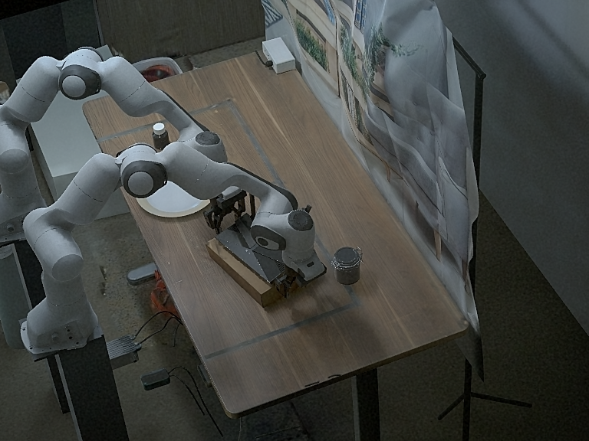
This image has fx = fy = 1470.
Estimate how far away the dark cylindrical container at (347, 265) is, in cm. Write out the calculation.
Real size ≈ 11.2 cm
Endpoints: (347, 246), (347, 284)
Apparent size = 284 - 246 = 38 px
Depth = focal length * real size / apparent size = 1470 * 11.2 / 38 = 433.3 cm
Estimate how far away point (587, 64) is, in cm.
459.6
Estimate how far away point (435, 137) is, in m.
4.021
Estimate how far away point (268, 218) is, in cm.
405.4
